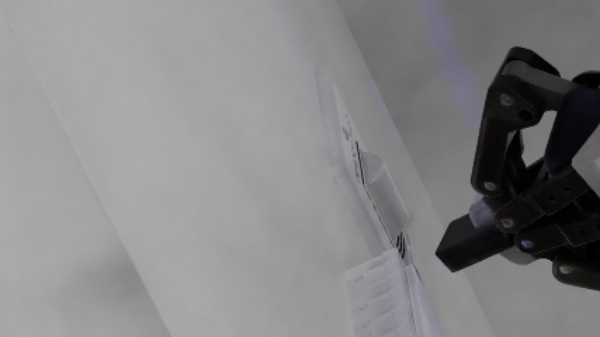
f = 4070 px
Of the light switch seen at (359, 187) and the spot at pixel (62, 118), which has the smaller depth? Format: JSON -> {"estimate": "spot at pixel (62, 118)"}
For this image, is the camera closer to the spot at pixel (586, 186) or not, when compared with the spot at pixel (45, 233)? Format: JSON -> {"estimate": false}
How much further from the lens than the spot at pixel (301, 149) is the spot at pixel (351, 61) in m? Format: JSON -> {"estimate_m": 0.24}
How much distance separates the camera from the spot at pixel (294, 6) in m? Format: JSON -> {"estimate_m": 1.67}
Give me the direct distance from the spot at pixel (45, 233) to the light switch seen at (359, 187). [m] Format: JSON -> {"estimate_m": 0.66}
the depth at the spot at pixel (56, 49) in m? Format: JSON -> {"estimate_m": 1.16}
